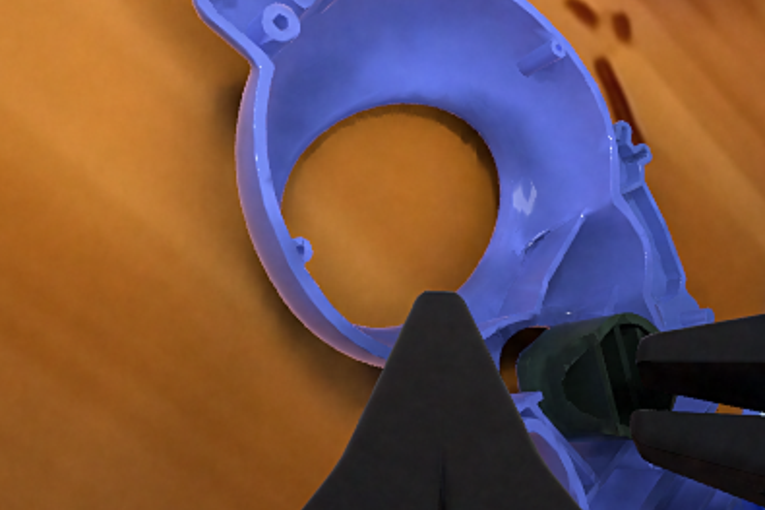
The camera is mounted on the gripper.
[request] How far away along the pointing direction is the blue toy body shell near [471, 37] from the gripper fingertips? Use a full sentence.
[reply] To be level with the blue toy body shell near [471, 37], the gripper must still advance 2.3 inches.
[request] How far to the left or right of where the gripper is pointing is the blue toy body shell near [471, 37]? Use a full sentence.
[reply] The sideways correction needed to align the end effector with the blue toy body shell near [471, 37] is 0.2 inches to the right.
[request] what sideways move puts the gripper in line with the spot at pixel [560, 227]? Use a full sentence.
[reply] Lining my fingers up with the spot at pixel [560, 227] takes a sideways move of 0.8 inches to the right.
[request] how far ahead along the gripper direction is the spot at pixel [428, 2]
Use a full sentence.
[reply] To be level with the spot at pixel [428, 2], the gripper must still advance 2.2 inches.
